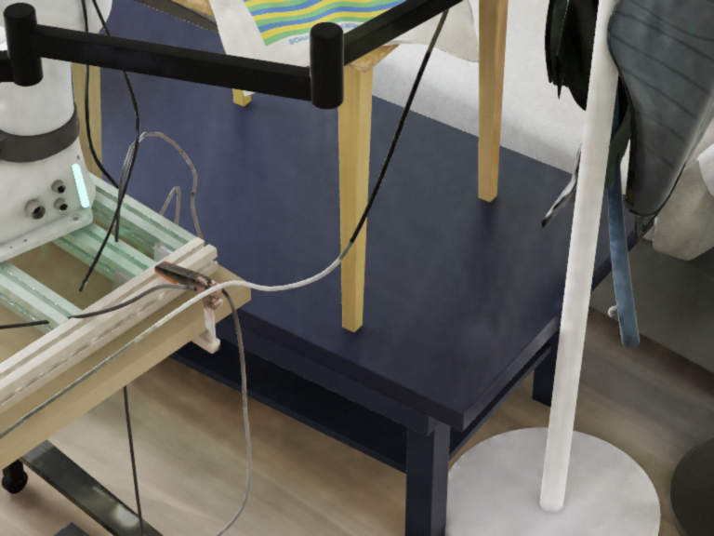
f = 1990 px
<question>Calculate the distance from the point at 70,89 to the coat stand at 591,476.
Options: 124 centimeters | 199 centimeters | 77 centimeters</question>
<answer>124 centimeters</answer>
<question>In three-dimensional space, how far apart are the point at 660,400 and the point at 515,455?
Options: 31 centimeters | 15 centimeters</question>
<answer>31 centimeters</answer>
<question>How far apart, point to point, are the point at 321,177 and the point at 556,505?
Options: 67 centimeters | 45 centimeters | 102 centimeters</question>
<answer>67 centimeters</answer>
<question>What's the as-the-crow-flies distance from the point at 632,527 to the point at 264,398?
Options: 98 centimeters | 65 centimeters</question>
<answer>65 centimeters</answer>
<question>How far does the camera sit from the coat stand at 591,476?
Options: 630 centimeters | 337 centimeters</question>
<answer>337 centimeters</answer>
